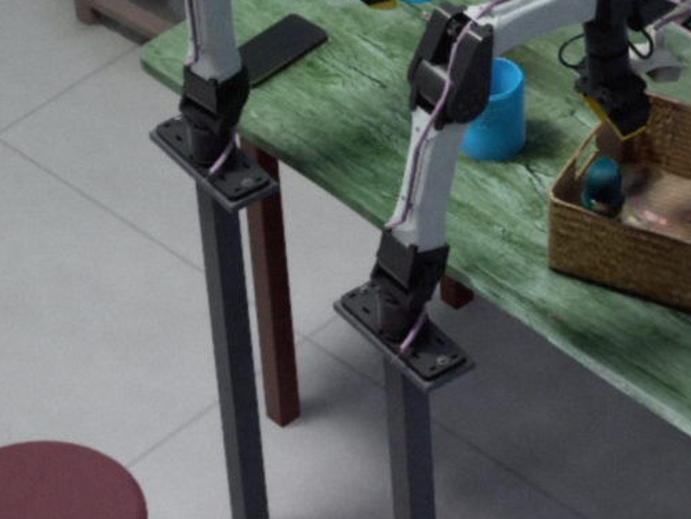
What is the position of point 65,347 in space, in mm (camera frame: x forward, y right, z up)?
(5511, -465, -145)

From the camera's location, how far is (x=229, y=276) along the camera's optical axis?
477.8 cm

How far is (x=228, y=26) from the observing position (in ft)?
14.80

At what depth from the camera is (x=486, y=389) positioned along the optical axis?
537.9 centimetres

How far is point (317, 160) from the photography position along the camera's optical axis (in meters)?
4.66

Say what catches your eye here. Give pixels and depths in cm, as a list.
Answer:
- black phone [272,51]: 483.1 cm

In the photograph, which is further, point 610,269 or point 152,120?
point 152,120

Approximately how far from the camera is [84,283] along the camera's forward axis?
562.8 centimetres

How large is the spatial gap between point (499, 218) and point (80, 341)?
3.897 feet

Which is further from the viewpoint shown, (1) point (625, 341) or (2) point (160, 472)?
(2) point (160, 472)

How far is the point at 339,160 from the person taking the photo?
4658mm

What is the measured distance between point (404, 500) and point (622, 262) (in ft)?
1.53

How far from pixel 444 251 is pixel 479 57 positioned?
30.2 centimetres

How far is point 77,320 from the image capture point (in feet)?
18.23

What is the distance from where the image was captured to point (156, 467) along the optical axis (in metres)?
5.29

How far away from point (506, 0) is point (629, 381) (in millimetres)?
532

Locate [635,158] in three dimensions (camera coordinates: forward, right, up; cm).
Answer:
(460.0, 40.3, 14.1)
